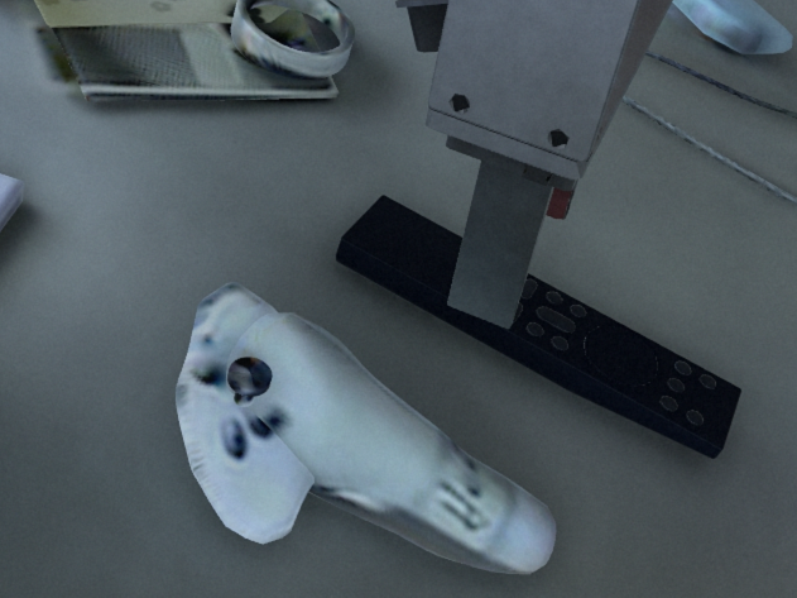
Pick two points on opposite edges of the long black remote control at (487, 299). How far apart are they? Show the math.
Actual size ≈ 16.7 cm
Edges: (352, 226), (729, 430)
Apparent size = √((729 - 352)² + (430 - 226)²) = 429 px
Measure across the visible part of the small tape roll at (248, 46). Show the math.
Actual size ≈ 5.8 cm
Edges: (234, 12), (349, 50)
Apparent size = √((349 - 234)² + (50 - 12)²) = 121 px
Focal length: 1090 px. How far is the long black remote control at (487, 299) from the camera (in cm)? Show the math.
Depth = focal length · actual size / apparent size = 1090 · 16.7 / 429 = 42.4 cm
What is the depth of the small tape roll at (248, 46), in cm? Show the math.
Depth = focal length · actual size / apparent size = 1090 · 5.8 / 121 = 52.2 cm
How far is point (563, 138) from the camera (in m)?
0.271
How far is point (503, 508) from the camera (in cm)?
34.0
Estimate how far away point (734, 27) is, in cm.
69.2
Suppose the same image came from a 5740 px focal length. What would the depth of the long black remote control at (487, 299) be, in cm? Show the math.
Depth = focal length · actual size / apparent size = 5740 · 16.7 / 429 = 223.4 cm
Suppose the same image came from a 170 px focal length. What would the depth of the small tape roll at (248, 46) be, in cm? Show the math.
Depth = focal length · actual size / apparent size = 170 · 5.8 / 121 = 8.1 cm
